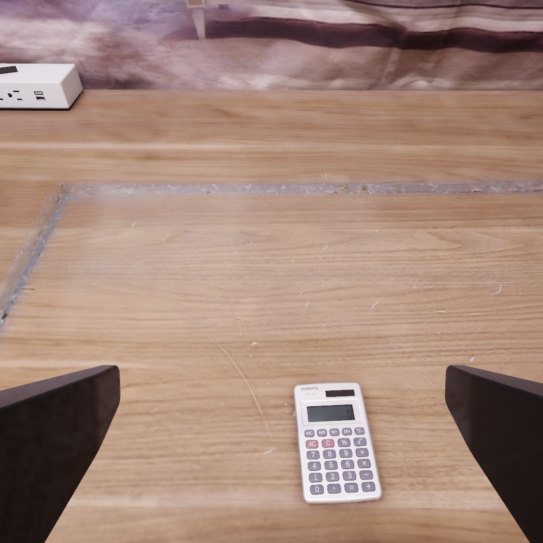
<question>The calculator length? Report lengths in cm.</question>
<answer>It measures roughly 8.8 cm.</answer>
<question>Jaw opening for the calculator? Report lengths in cm.</question>
<answer>About 5.7 cm across.</answer>
<question>What's farther from the viewpoint: the white box or the calculator?</question>
<answer>The white box, it's more distant.</answer>
